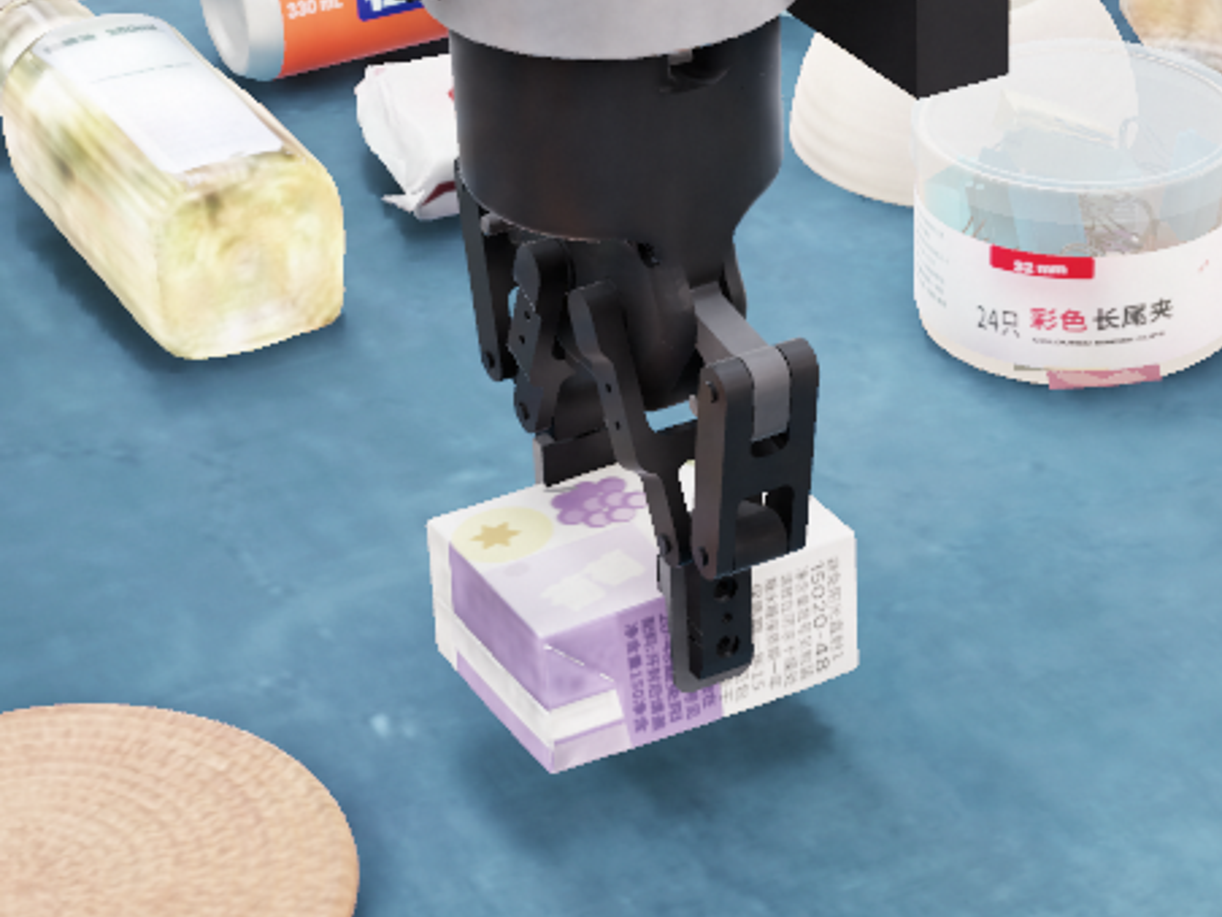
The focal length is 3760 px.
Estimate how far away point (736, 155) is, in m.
0.84
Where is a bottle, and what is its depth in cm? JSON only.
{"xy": [252, 266], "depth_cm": 111.8}
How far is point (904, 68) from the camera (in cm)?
85.0
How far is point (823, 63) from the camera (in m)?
1.22
